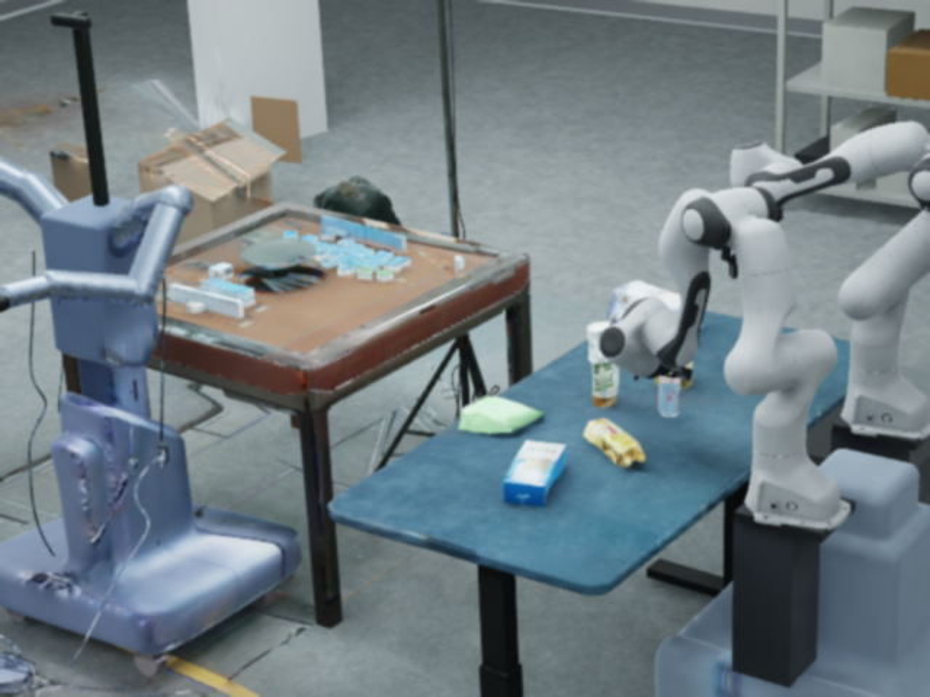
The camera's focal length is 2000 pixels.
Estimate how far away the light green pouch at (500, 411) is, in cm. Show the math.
Physical span ~ 17.4 cm
Endpoints: (465, 405), (537, 418)
Span in pixels = sqrt((537 - 465)**2 + (418 - 405)**2) = 73 px
Depth = focal length * physical span / span in pixels = 2000 * 17.4 / 73 = 476.7 cm
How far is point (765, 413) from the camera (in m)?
4.198
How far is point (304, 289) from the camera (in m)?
5.727
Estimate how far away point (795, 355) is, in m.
4.131
